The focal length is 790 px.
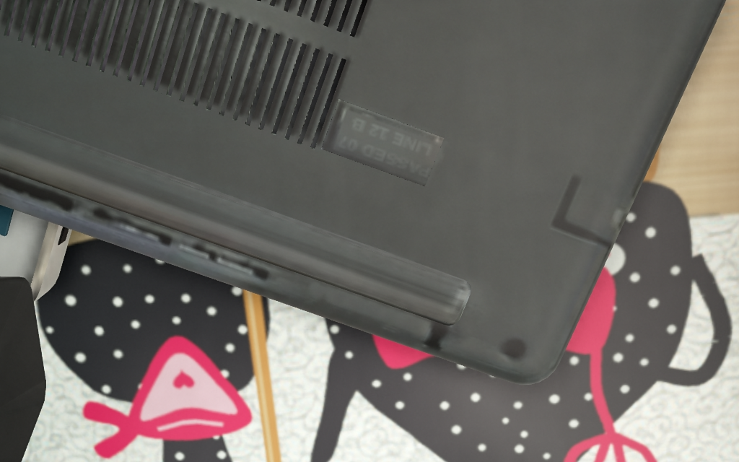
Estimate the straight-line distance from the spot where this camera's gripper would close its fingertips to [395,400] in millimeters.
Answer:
136

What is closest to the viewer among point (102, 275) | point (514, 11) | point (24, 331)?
point (24, 331)

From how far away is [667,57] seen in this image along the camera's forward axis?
0.557 feet

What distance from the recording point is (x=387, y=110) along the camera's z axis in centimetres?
17.2

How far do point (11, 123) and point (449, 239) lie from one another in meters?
0.100

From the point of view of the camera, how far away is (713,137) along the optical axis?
0.648ft

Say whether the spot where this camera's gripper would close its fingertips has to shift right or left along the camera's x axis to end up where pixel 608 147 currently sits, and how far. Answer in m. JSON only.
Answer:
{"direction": "right", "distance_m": 0.044}

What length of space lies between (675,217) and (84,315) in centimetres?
15.7

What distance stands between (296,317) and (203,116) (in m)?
0.064

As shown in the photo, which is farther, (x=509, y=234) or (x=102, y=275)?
(x=102, y=275)

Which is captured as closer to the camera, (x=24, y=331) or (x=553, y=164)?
(x=24, y=331)

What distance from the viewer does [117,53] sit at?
16.9 centimetres

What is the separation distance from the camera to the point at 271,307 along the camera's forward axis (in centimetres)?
21.0

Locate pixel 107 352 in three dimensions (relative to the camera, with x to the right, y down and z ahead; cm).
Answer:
(-7.1, 3.3, 21.4)

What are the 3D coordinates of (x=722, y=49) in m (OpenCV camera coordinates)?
(0.086, -0.044, 0.192)

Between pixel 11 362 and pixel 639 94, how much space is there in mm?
139

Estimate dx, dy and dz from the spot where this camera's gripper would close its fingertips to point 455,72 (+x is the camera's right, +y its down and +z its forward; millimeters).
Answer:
(10, -45, 85)

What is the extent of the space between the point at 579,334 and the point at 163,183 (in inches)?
4.51

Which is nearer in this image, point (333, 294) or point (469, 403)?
point (333, 294)

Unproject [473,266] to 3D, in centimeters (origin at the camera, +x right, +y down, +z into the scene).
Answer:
(2.4, 0.8, 18.1)

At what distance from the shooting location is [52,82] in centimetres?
17.1

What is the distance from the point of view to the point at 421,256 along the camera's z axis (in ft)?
0.591

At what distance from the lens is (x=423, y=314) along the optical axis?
0.600 ft

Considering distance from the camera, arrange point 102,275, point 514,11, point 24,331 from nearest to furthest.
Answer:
point 24,331
point 514,11
point 102,275

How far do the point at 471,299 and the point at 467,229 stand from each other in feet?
0.055

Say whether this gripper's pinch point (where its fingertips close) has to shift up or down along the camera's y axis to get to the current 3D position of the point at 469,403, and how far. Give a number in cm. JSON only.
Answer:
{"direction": "down", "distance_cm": 3.6}

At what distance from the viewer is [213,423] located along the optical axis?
219 millimetres
